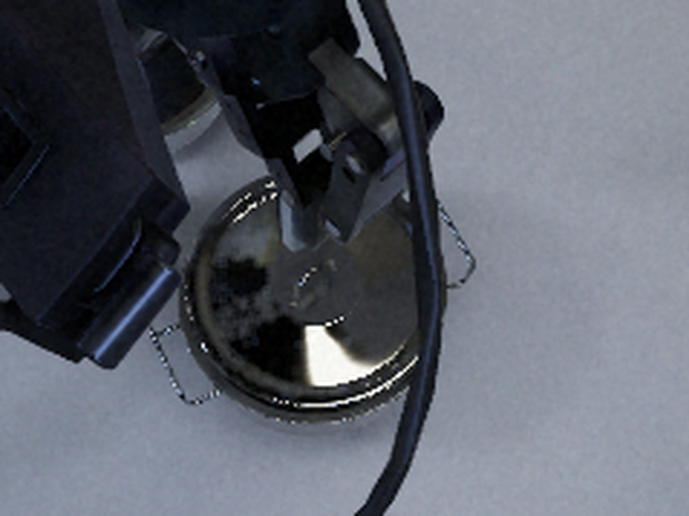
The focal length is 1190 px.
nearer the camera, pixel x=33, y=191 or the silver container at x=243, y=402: pixel x=33, y=191
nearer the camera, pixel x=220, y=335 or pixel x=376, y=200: pixel x=376, y=200
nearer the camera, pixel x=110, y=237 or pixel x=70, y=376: pixel x=110, y=237
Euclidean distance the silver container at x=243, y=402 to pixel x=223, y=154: 13 cm
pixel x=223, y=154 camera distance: 52 cm
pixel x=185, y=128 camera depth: 50 cm
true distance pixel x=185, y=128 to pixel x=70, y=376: 11 cm
